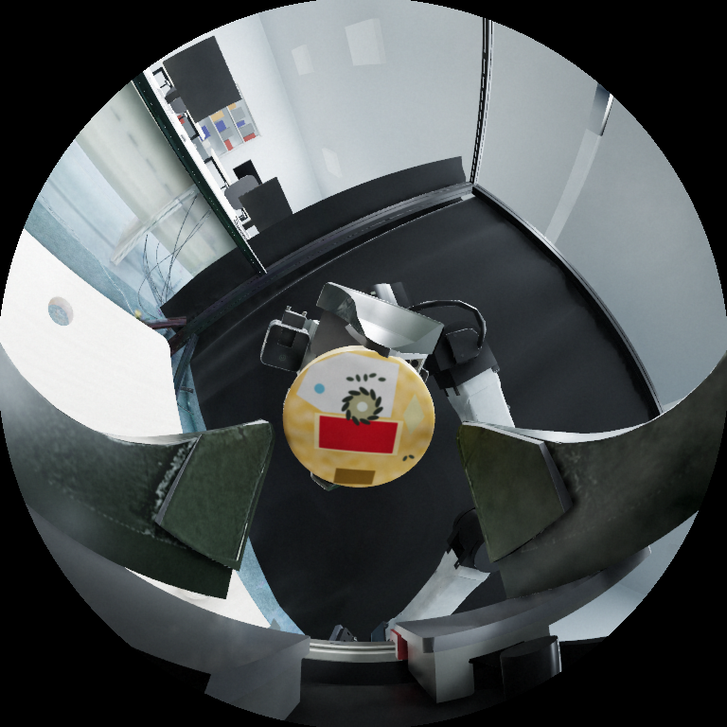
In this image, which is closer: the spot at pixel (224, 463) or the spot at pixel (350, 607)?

spot at pixel (224, 463)

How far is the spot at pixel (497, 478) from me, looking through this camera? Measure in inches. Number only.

2.8

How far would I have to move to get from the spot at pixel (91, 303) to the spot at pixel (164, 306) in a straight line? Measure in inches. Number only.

46.1

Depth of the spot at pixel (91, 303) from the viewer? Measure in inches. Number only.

8.4

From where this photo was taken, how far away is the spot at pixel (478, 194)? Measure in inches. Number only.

47.7

